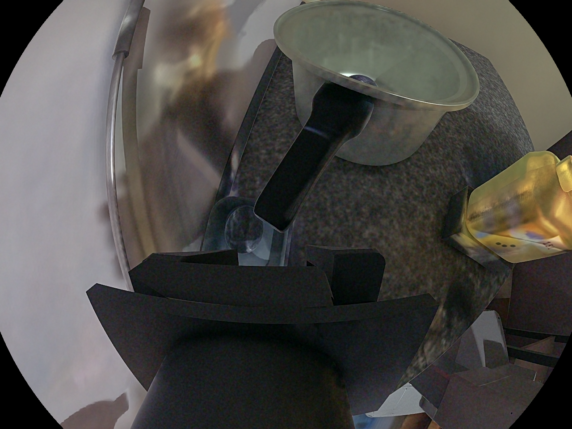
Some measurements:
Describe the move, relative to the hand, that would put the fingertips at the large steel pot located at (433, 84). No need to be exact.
Estimate: 0.23 metres right, 0.20 metres up and 0.13 metres forward.

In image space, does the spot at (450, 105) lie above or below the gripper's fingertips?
The spot at (450, 105) appears above the gripper's fingertips in the image.

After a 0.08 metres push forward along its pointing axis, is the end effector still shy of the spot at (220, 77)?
Yes.

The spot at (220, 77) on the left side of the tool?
Yes.

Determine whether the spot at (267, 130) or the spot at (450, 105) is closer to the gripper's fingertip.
The spot at (450, 105) is the closer one.

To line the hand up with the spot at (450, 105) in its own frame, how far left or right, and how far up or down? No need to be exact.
The in-plane displacement from the gripper axis to the spot at (450, 105) amounts to 0.15 metres right and 0.12 metres up.

